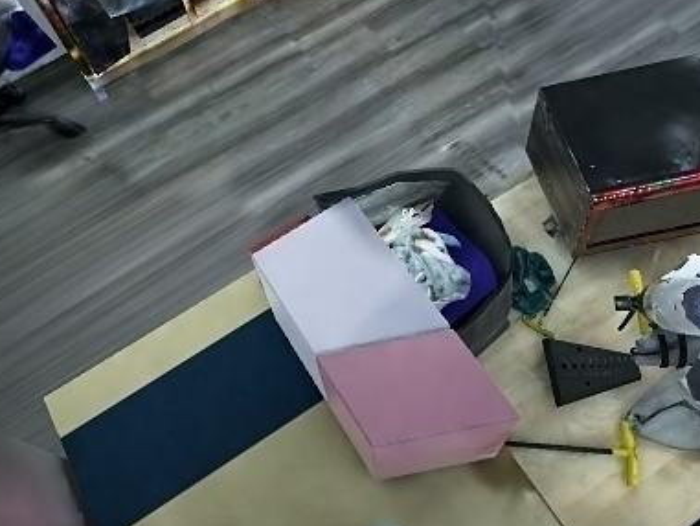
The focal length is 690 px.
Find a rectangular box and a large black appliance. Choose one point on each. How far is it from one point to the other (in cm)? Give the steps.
Rectangular box: pixel (361, 287), depth ≈ 109.7 cm
Large black appliance: pixel (647, 160), depth ≈ 151.0 cm
Gap in the image plane ≈ 69.6 cm
Depth gap = 151.0 - 109.7 = 41.3 cm
Total distance = √(gap in the image plane² + depth gap²) = √(69.6² + 41.3²) = 80.9 cm
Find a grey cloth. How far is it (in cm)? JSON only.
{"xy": [667, 405], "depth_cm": 147.7}
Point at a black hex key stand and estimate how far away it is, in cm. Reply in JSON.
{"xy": [574, 363], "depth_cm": 155.0}
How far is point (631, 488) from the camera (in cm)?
144.4
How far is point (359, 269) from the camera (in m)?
1.114
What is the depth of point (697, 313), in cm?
98.7
